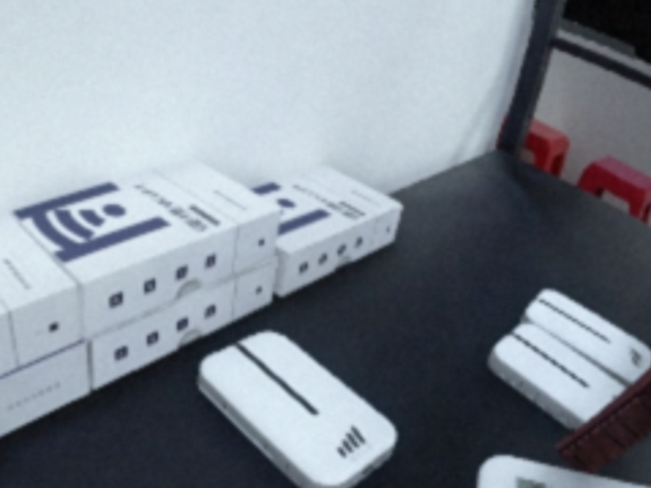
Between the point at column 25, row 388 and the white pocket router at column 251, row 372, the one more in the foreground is the point at column 25, row 388.
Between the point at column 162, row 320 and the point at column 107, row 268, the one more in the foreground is the point at column 107, row 268.
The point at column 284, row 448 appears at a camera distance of 27.2 centimeters.
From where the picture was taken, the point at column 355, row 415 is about 29.9 centimeters away.
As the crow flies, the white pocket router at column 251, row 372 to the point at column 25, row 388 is 12.1 centimeters.
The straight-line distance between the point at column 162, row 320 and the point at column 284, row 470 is 10.7 centimeters.
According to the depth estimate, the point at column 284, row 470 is 27.3 centimeters from the camera.
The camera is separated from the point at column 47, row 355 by 26.1 centimeters.
